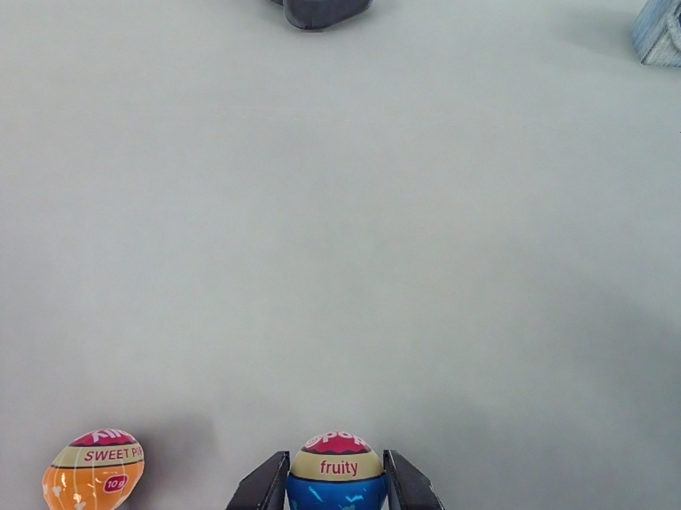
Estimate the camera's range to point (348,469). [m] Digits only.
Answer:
0.082
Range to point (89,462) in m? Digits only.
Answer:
0.102
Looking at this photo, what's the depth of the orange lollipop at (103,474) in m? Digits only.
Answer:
0.101
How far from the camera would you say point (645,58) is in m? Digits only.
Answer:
0.295
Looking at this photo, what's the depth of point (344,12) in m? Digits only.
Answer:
0.318
